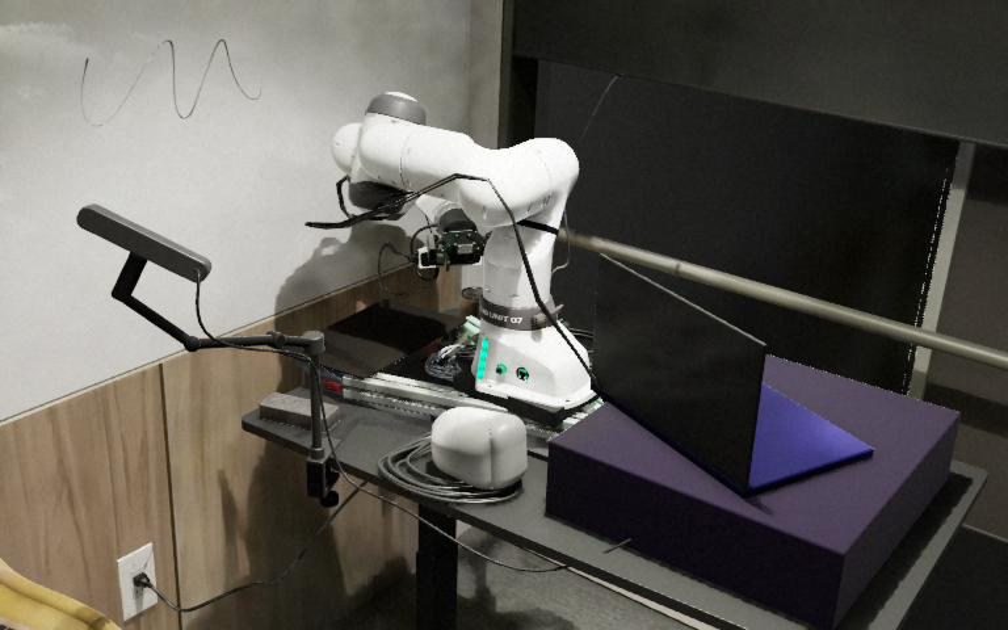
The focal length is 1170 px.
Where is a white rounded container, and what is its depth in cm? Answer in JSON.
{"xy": [475, 450], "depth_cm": 169.7}
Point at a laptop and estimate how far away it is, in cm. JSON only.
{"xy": [740, 419], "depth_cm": 150.8}
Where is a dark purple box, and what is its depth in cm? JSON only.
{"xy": [710, 534], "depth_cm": 154.1}
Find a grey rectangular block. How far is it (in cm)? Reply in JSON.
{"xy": [272, 410], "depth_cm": 192.2}
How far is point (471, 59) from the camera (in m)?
2.762
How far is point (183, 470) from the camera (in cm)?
237.4
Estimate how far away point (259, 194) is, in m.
2.331
